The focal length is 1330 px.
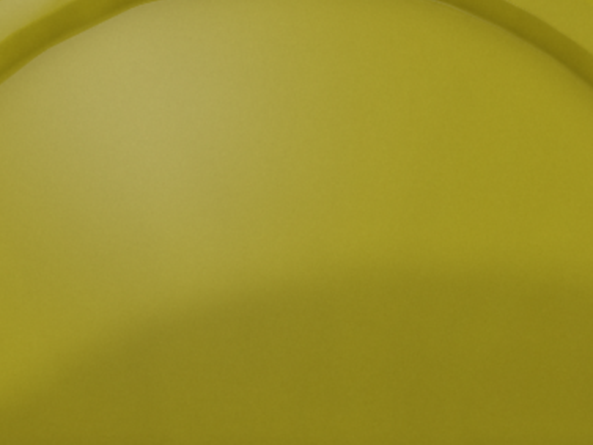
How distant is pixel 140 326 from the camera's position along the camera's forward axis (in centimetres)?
8.2

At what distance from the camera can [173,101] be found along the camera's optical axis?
84mm

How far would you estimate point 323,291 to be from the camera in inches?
3.23

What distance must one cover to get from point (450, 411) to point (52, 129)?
3.0cm

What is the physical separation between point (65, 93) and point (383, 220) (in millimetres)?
22

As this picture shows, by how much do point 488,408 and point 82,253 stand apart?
0.087 feet

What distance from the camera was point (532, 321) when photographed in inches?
3.23

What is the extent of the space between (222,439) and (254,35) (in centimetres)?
2.6

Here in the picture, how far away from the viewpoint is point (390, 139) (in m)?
0.084

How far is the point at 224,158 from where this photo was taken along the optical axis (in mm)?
84

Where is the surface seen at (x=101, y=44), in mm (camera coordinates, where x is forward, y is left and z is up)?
(85, 12, 11)

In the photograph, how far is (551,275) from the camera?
82 millimetres

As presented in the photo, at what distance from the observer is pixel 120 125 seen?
84mm

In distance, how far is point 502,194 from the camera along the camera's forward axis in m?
0.083

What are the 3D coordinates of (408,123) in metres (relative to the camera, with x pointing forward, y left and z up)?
(0.084, -0.007, 0.006)

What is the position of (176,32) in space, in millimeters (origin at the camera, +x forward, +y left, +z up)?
(85, 8, 12)
